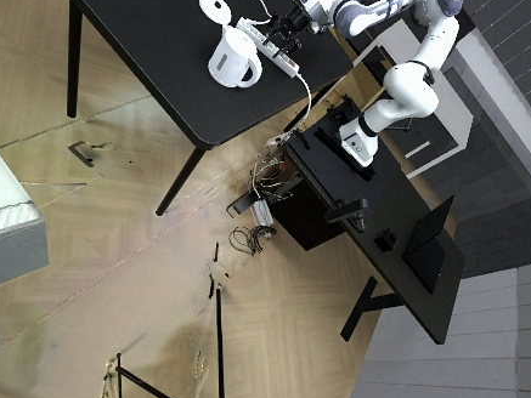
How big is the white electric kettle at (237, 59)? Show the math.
Real size ≈ 17.5 cm
Edges: (215, 51), (261, 68)
Apparent size = sqrt((261 - 215)^2 + (68 - 51)^2) = 49 px
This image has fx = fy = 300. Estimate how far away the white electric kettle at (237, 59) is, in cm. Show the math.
Depth = focal length * real size / apparent size = 300 * 17.5 / 49 = 107.1 cm
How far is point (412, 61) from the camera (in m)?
1.145
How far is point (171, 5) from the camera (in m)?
1.165
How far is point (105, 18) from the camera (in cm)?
97.9
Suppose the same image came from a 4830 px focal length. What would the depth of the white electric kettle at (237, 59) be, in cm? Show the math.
Depth = focal length * real size / apparent size = 4830 * 17.5 / 49 = 1725.0 cm
